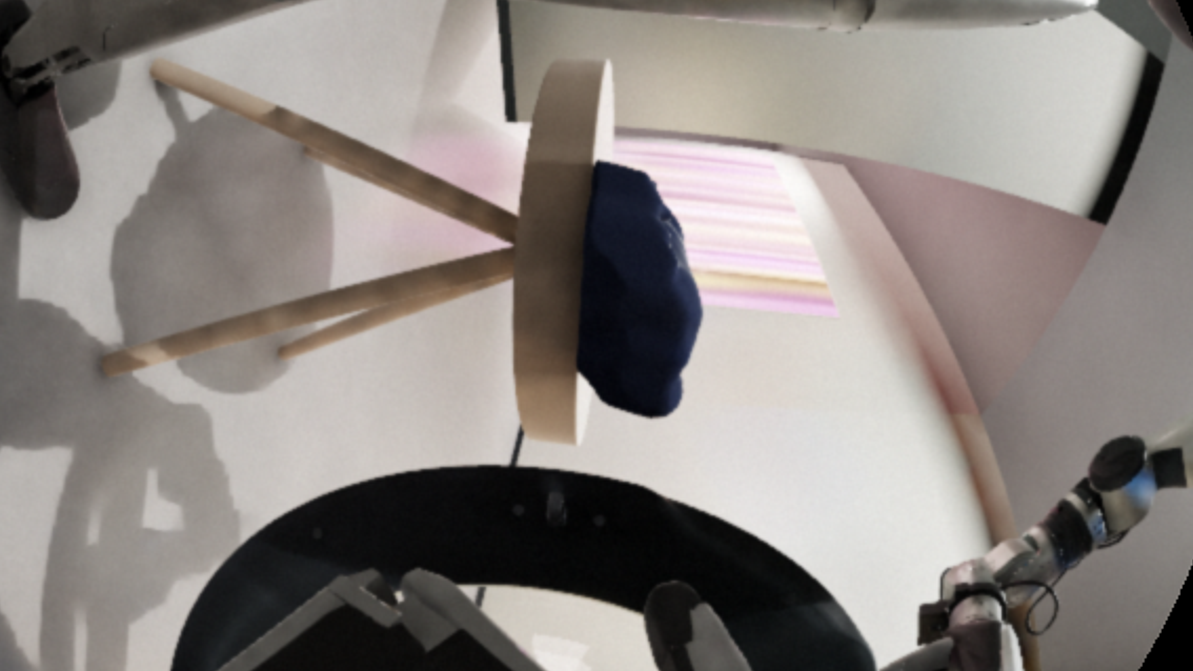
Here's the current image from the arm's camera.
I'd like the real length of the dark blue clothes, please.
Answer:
4.9 in.
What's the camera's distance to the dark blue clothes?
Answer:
9.1 in.
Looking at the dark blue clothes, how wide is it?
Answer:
2.3 in.
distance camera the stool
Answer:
10.6 in.
